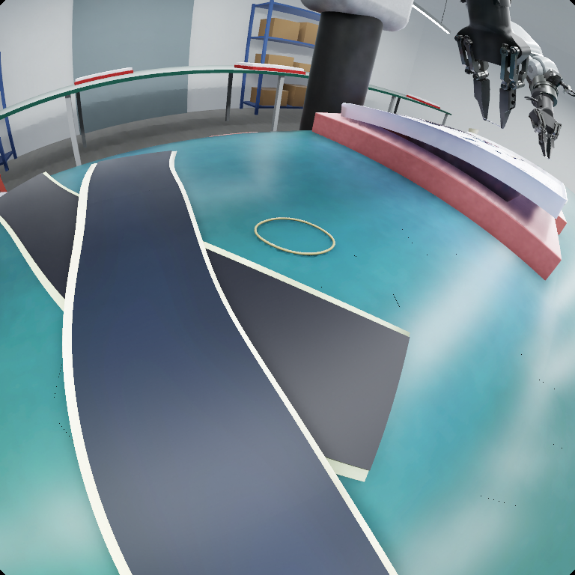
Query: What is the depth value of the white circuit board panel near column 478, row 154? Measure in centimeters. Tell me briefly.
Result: Estimated at 23.4 cm.
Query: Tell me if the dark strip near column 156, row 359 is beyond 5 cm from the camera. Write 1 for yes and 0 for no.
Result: 1
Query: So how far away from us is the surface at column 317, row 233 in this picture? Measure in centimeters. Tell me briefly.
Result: Close to 19.2 cm.
